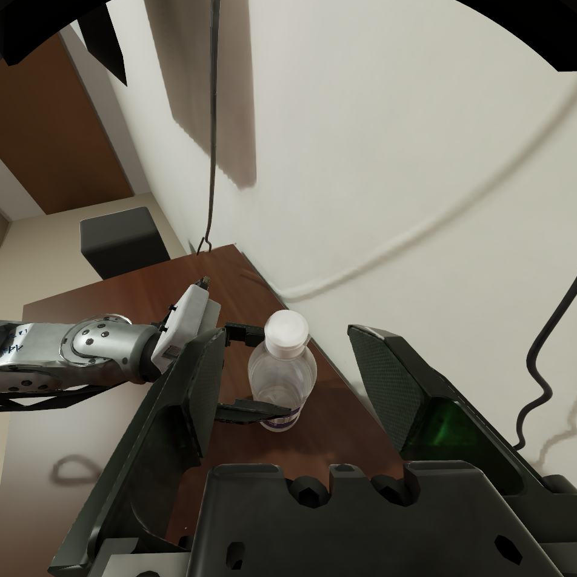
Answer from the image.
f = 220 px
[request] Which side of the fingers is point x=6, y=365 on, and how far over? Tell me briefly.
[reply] Relative to the jaws, the side-to-side position of point x=6, y=365 is 20.8 centimeters left.
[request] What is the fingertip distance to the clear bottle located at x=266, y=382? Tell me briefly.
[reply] The clear bottle located at x=266, y=382 is located 9.2 centimeters from the end effector's fingertips.
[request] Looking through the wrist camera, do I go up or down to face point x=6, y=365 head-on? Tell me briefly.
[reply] Aiming the end effector at point x=6, y=365 requires, in the camera image, a move down.
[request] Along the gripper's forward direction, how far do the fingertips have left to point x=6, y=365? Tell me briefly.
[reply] Along the gripper's pointing direction, point x=6, y=365 lies ahead of the fingertips by 3.8 centimeters.
